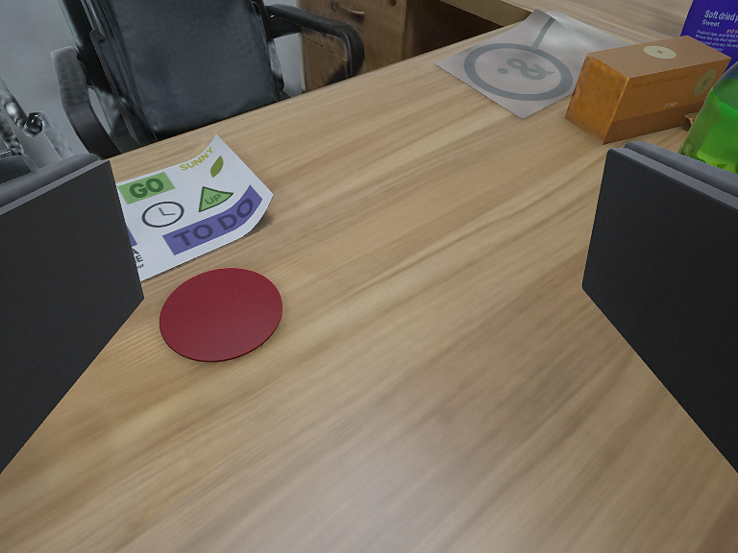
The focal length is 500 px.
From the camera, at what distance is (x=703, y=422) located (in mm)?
64

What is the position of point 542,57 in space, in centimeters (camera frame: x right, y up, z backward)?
(24.5, 31.1, -70.3)

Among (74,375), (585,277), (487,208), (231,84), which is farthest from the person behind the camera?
(231,84)

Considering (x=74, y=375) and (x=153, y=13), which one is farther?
(x=153, y=13)

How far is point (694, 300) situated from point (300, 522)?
257mm

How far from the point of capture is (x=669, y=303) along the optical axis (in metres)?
0.071

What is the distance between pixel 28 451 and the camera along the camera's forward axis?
11.55 inches

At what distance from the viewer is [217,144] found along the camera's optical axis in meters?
0.493

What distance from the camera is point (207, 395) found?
323 mm

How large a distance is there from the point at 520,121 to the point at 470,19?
76.6cm

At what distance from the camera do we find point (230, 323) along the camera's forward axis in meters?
0.360

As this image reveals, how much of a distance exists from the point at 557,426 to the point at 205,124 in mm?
1004

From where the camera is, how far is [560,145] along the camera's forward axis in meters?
0.547

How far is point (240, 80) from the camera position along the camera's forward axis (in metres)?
1.101

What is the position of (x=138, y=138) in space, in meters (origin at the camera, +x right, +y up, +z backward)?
(-0.486, 0.291, -1.049)

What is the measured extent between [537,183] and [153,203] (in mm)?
368

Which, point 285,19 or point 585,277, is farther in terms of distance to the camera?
point 285,19
